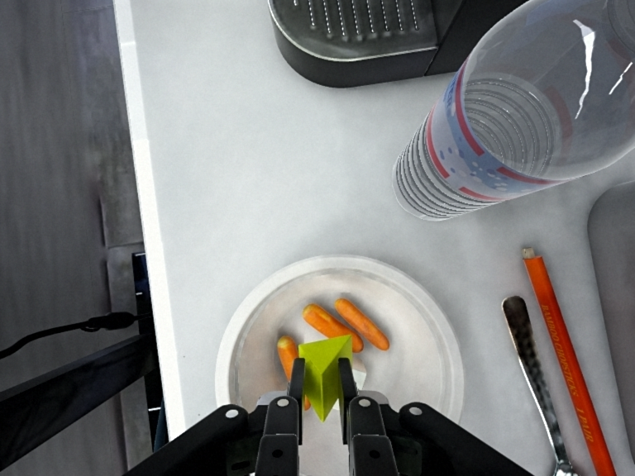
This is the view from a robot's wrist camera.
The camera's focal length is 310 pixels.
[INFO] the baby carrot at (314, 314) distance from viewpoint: 234 millimeters
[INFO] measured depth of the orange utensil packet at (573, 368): 231 millimeters
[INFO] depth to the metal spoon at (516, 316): 246 millimeters
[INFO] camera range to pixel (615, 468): 240 millimeters
